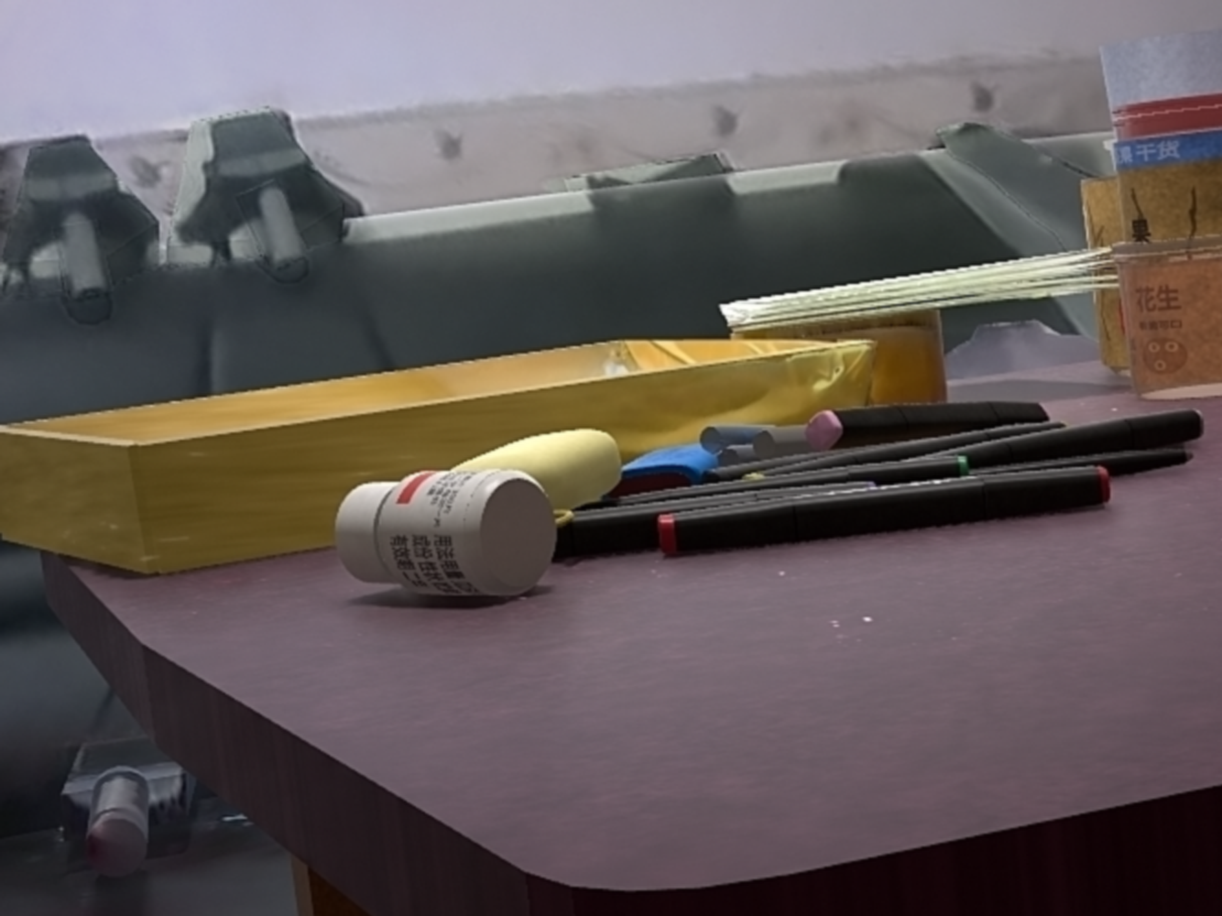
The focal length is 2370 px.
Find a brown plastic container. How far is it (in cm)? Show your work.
Location: (1200, 343)
Edges: (1199, 236), (1216, 395)
Apparent span = sqrt((1216 - 1199)^2 + (395 - 236)^2) = 160 px
Real span ≈ 7.2 cm
Depth = focal length * real span / apparent span = 2370 * 7.2 / 160 = 106.7 cm
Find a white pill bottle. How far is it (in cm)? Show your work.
Location: (495, 548)
Edges: (377, 532), (556, 532)
Apparent span = 556 - 377 = 179 px
Real span ≈ 5.2 cm
Depth = focal length * real span / apparent span = 2370 * 5.2 / 179 = 68.8 cm
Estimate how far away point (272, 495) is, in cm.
84.3
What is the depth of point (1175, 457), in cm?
80.4
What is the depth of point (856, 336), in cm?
114.1
